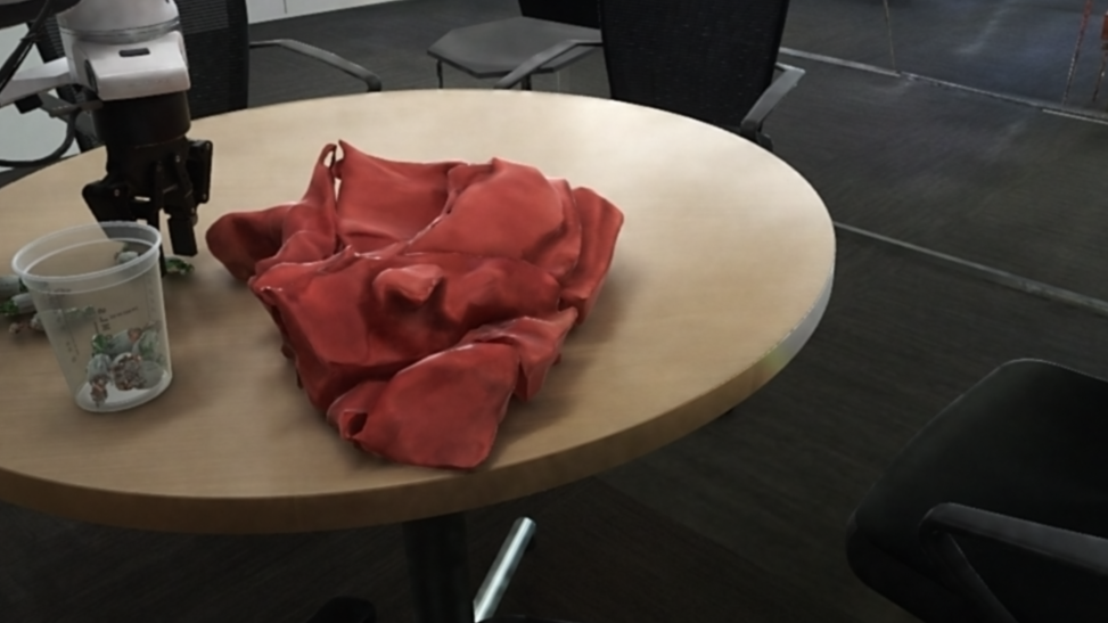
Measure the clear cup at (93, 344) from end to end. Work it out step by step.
Physical size ≈ 13.6 cm
Edge pixels: (84, 225), (98, 411)
Apparent size = √((98 - 84)² + (411 - 225)²) = 187 px
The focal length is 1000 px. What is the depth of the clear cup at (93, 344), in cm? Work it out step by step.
Depth = focal length × physical size / apparent size = 1000 × 13.6 / 187 = 72.7 cm
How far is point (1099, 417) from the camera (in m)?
1.168
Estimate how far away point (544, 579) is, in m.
1.582
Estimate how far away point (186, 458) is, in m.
0.673
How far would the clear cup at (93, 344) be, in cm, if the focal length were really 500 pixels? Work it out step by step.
Depth = focal length × physical size / apparent size = 500 × 13.6 / 187 = 36.4 cm
